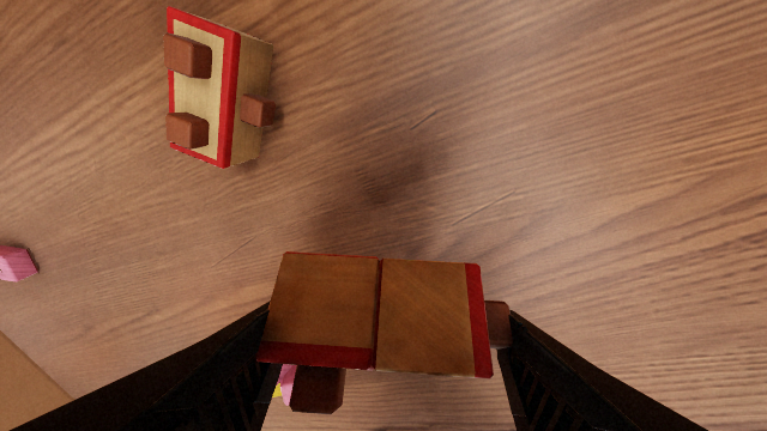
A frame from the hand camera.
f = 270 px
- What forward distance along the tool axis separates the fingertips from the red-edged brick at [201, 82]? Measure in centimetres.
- 5.8 cm.
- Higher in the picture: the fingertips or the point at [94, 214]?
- The point at [94, 214].
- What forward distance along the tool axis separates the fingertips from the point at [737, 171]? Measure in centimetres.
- 5.9 cm.
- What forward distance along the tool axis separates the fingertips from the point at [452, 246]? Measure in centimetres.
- 7.4 cm.
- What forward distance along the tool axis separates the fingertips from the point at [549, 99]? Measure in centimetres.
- 7.0 cm.
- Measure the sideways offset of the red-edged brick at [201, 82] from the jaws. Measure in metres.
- Left 0.090 m.
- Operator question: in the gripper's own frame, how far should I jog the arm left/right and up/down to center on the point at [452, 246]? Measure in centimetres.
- Right 3.6 cm; down 1.4 cm.
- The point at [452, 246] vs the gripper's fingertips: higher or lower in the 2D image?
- Higher.
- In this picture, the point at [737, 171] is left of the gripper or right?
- Right.
